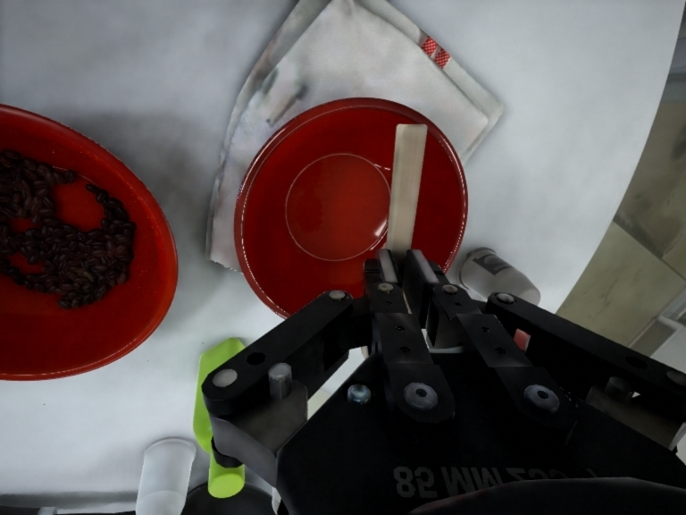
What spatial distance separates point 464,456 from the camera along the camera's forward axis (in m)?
0.070

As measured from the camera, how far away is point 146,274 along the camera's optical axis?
0.813 ft

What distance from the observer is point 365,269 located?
0.152 m

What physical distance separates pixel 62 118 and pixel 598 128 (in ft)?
1.425

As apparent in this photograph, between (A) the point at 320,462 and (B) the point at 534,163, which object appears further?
(B) the point at 534,163

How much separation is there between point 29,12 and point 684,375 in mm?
327

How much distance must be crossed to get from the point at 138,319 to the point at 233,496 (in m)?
0.264

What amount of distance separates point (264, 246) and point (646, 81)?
38.2 centimetres

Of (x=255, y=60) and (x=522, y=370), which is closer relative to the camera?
(x=522, y=370)

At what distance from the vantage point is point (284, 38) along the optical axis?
8.82 inches

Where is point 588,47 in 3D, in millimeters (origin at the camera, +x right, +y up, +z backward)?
(208, 178, -295)

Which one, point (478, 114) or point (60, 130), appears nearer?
point (60, 130)

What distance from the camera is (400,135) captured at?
142mm

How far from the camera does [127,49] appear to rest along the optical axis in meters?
0.211

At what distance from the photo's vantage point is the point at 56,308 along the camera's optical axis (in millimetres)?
246

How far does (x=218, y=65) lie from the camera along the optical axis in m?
0.227

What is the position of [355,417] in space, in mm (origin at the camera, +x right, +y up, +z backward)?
(3, -36, -78)

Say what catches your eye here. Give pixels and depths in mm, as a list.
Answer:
- red bowl [35,328]: 236 mm
- wooden spoon [406,138]: 142 mm
- small white bottle [159,463]: 311 mm
